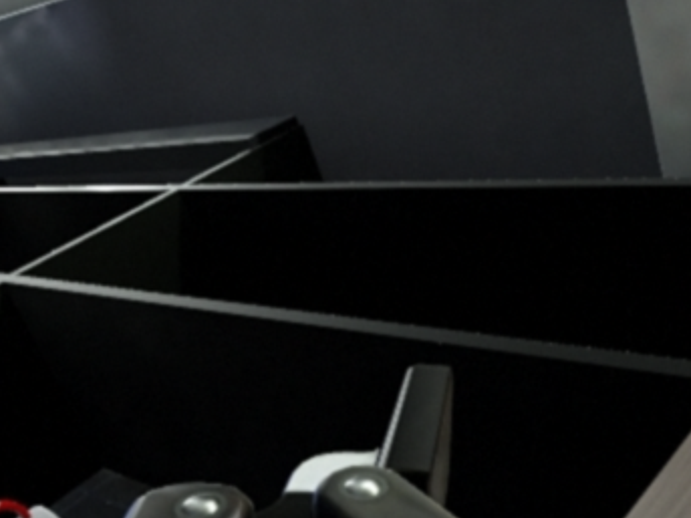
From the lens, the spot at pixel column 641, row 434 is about 0.65 metres away.
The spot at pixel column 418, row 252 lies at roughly 1.22 metres from the camera.
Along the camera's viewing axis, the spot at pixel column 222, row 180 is 1.61 metres out.
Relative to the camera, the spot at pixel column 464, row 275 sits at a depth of 1.17 metres.
